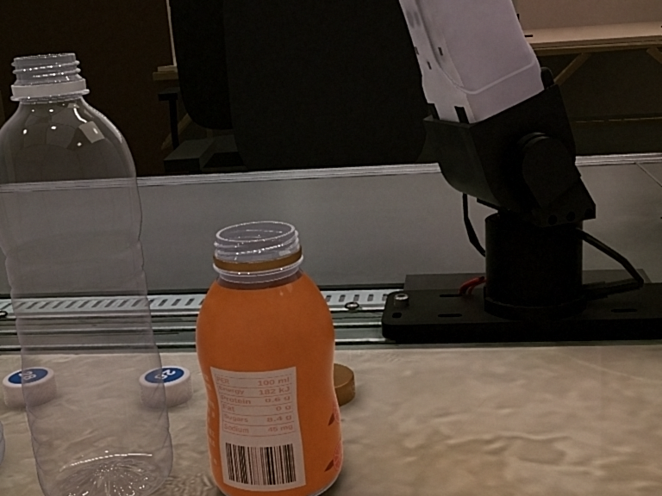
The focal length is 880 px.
**For my depth test, please say which of the orange bottle at 254,395 and the point at 514,448 is the farther object.**
The point at 514,448.

**31 inches: is the clear bottle at 81,408 farther than that from the camera? Answer yes or no.**
No.

**Is the distance from the camera to the point at 404,199 smaller than the distance from the camera to the point at 403,117? Answer yes or no.**
Yes.

**Please estimate how far the orange bottle at 254,395 lies from the clear bottle at 81,408.**
3.0 inches.

**Looking at this photo, is the point at 187,182 farther from the camera than the point at 202,390? Answer yes or no.**
Yes.

**How far does the camera sit from the point at 446,43?**
19.8 inches.

**Is the point at 295,300 at less than 7 inches from the camera? Answer yes or no.**
No.

